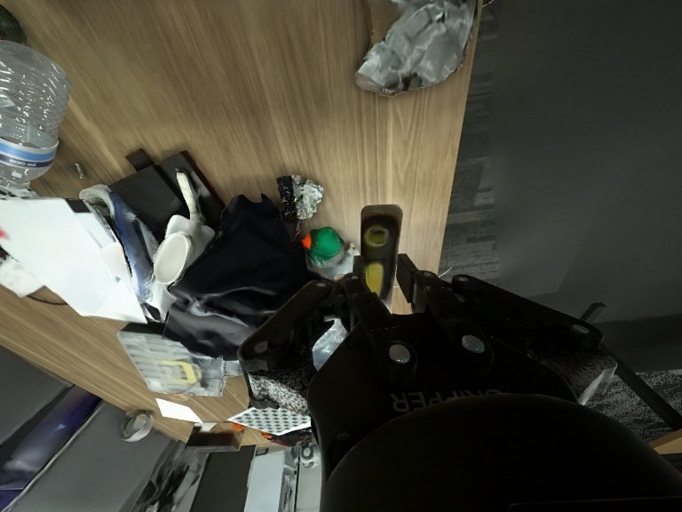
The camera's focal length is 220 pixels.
Could you work out the distance between the green toy near (318, 240) and the white round disc near (170, 259)?
Answer: 23.7 cm.
Which object has the greater depth, the green toy near (318, 240) or the point at (376, 337)?
Answer: The green toy near (318, 240).
How far is the point at (376, 337) located from the point at (15, 366)?
Answer: 120.3 cm.
For this image, is the camera closer to the point at (321, 116) or not, when compared with the point at (241, 188)? True or false?
Answer: True.
